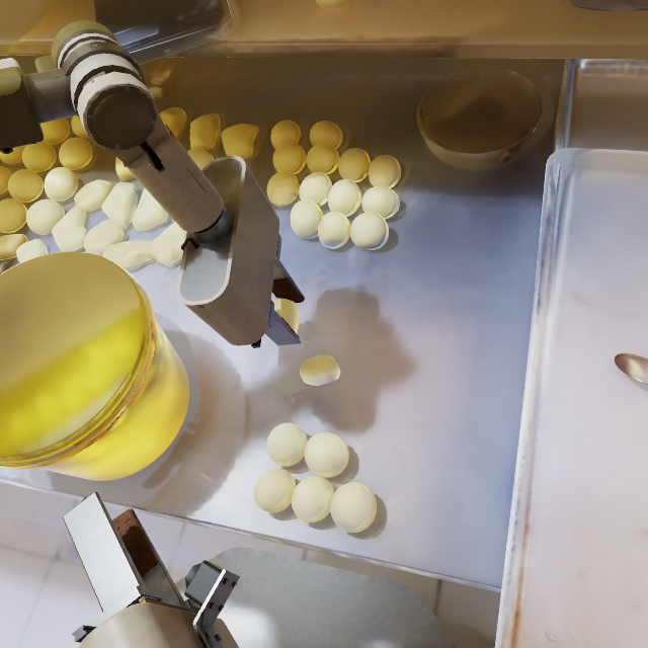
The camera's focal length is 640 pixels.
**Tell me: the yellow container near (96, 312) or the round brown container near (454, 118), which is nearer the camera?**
the yellow container

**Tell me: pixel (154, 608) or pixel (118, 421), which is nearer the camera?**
pixel (154, 608)

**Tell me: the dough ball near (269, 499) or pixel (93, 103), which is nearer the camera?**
pixel (93, 103)

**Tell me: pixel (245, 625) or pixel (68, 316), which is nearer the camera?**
pixel (68, 316)

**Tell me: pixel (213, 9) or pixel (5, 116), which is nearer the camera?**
pixel (5, 116)

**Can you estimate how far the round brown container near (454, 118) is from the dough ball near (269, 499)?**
roughly 52.1 cm

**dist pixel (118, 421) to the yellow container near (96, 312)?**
roughly 10.5 cm

